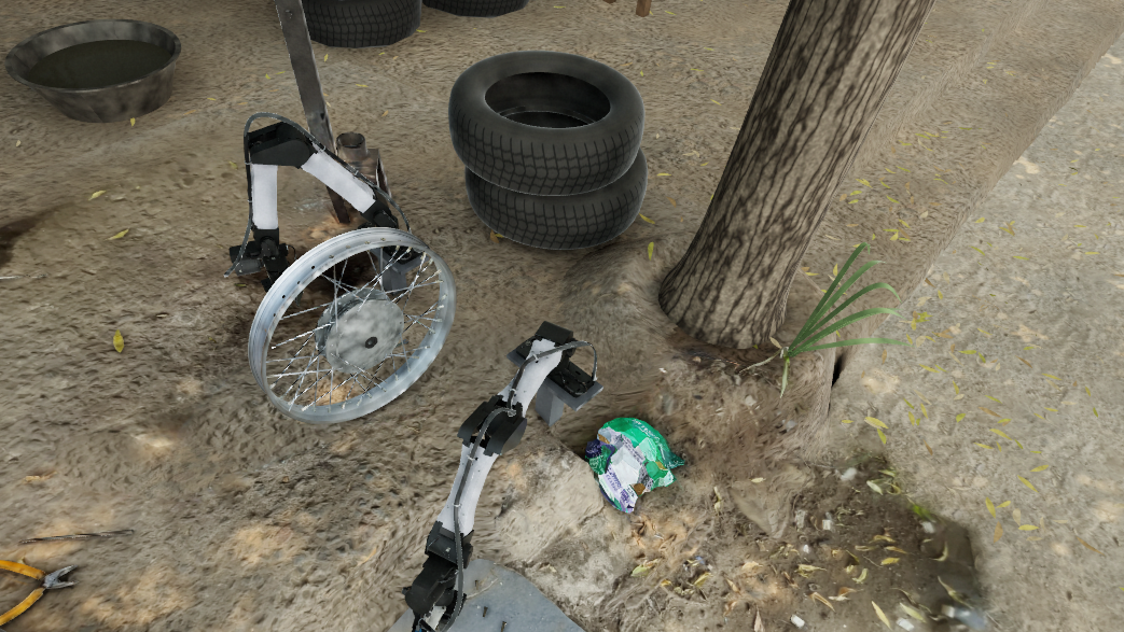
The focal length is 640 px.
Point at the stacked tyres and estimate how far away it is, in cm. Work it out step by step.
Pixel: (519, 113)
Edge pixels: (542, 50), (553, 249)
Size in the image = √((553 − 542)² + (249 − 50)²) = 199 px
Actual size ≈ 65.1 cm
Distance = focal length × actual size / size in the image = 640 × 65.1 / 199 = 209.4 cm
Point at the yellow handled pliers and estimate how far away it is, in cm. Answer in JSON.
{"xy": [41, 575], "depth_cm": 127.2}
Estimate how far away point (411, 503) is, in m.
1.44
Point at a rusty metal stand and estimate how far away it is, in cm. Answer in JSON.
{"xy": [313, 96], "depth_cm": 178.9}
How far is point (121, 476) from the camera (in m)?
1.44
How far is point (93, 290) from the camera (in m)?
1.80
